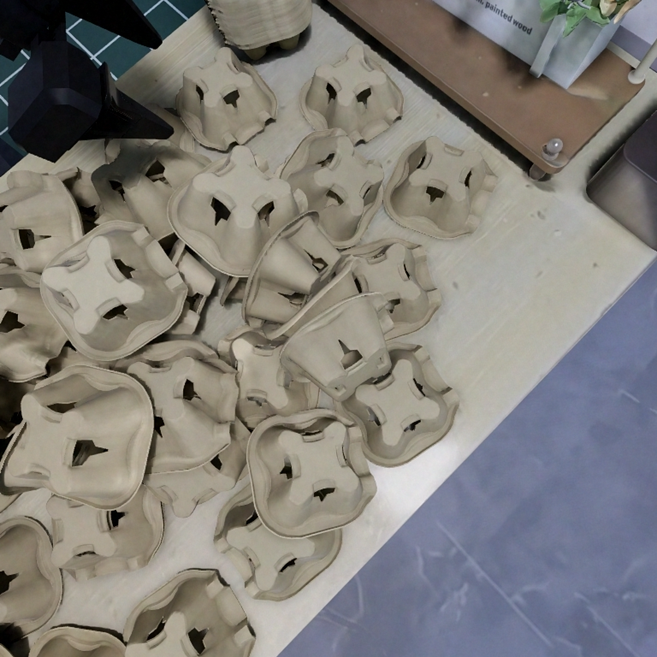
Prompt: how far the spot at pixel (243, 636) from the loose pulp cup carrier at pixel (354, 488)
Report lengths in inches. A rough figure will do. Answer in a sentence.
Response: My estimate is 7 inches.

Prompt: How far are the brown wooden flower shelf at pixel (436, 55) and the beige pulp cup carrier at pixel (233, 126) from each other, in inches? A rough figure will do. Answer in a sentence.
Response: It comes to 9 inches.

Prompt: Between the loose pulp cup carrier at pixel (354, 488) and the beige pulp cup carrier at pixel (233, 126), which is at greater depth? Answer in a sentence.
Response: I think the beige pulp cup carrier.

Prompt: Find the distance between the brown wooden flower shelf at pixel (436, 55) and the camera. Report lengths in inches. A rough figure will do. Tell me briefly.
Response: Around 19 inches.

